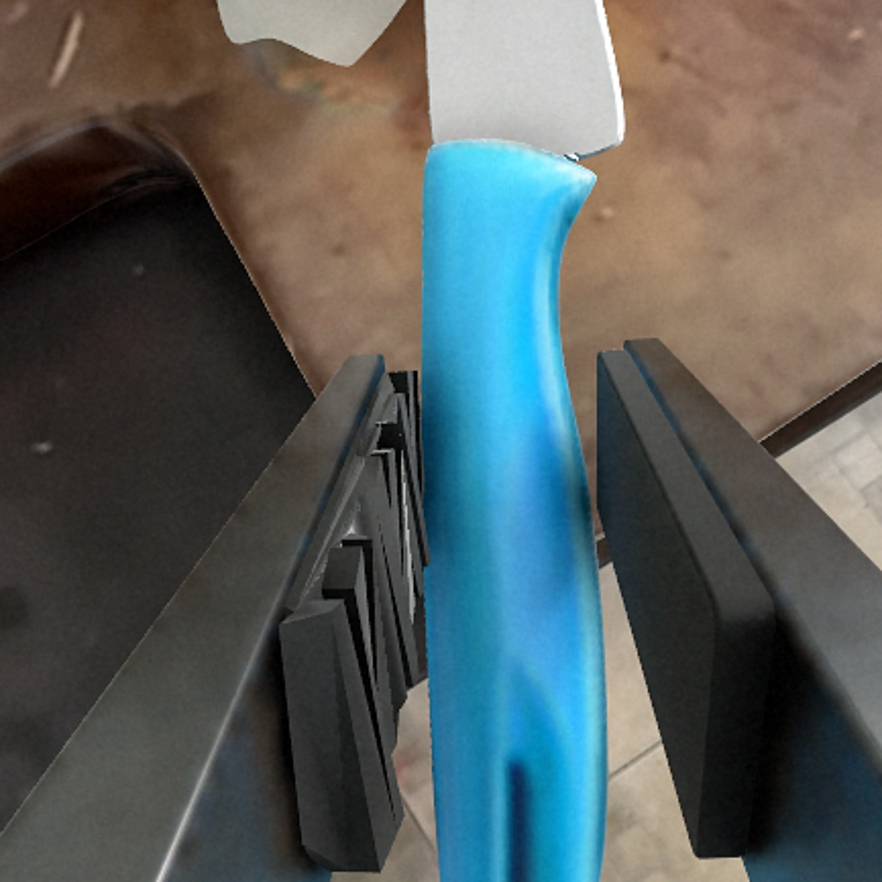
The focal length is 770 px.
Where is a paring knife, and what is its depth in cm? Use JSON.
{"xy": [524, 656], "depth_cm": 8.2}
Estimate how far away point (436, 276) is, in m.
0.08
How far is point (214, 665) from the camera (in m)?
0.04
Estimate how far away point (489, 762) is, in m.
0.08
